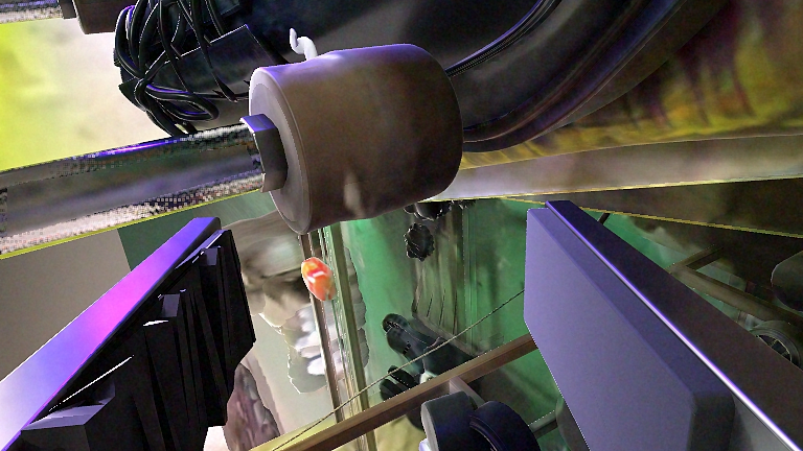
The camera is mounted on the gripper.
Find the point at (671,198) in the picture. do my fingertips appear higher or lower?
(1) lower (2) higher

(1) lower

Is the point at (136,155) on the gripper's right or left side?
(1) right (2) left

(2) left

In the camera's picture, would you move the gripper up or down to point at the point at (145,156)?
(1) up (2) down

(1) up

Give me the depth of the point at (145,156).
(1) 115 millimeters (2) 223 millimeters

(1) 115 millimeters

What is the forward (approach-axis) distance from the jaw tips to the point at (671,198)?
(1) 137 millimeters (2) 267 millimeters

(2) 267 millimeters

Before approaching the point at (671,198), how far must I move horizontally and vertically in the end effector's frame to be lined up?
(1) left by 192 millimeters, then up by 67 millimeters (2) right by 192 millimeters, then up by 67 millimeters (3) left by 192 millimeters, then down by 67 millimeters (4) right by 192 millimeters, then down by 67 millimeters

(4) right by 192 millimeters, then down by 67 millimeters

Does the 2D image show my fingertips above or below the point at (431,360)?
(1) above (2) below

(1) above

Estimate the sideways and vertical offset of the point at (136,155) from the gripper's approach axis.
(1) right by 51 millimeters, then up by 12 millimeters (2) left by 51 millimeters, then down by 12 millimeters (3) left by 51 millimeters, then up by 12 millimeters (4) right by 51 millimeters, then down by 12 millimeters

(3) left by 51 millimeters, then up by 12 millimeters

